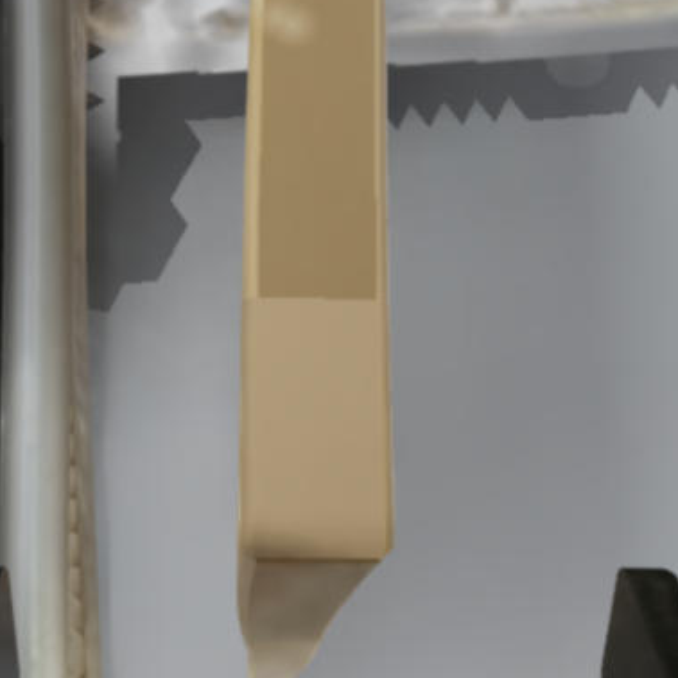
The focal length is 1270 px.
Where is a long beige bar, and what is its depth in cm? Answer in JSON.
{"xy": [320, 162], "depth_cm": 18.0}
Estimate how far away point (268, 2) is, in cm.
18.7
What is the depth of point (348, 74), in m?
0.184
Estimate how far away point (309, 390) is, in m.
0.171
